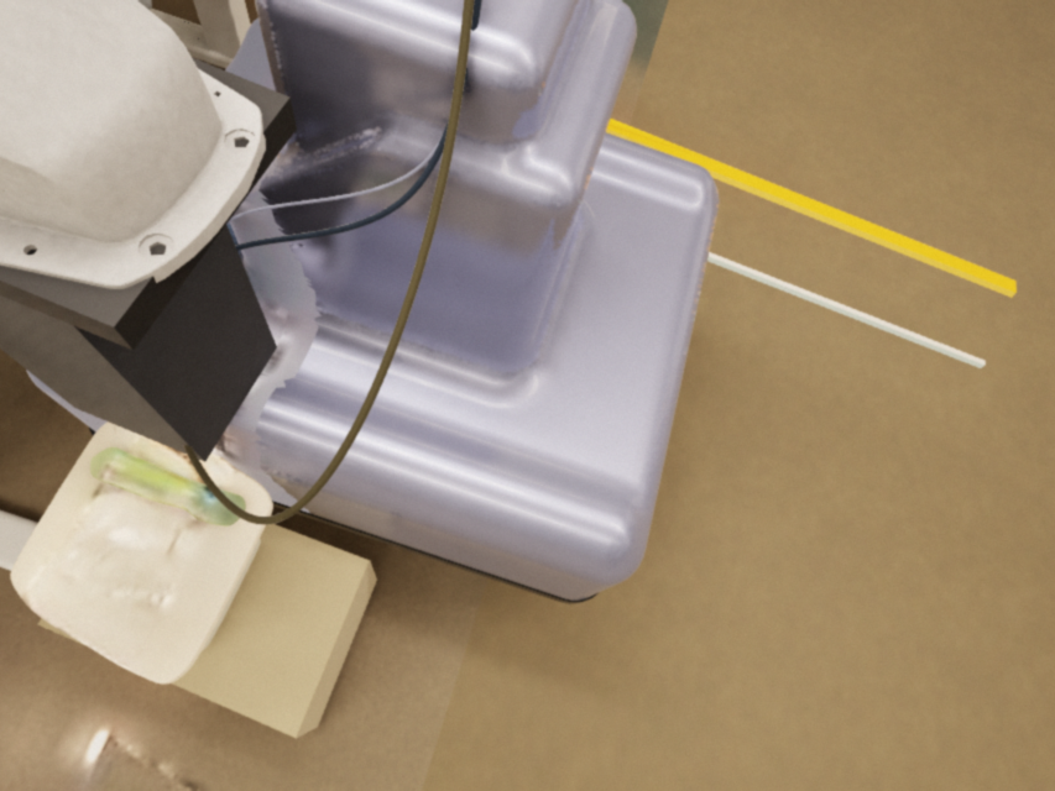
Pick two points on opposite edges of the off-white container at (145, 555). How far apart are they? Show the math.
True size ≈ 21.0 cm
Opposite edges: (53, 500), (226, 604)
Apparent size = √((226 − 53)² + (604 − 500)²) = 202 px
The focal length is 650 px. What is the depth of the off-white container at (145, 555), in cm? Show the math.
Depth = focal length × true size / apparent size = 650 × 21.0 / 202 = 67.6 cm
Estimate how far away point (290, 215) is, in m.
0.60
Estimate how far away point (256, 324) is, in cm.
63.2
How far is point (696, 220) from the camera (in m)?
0.89
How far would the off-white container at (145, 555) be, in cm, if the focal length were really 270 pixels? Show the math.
Depth = focal length × true size / apparent size = 270 × 21.0 / 202 = 28.1 cm
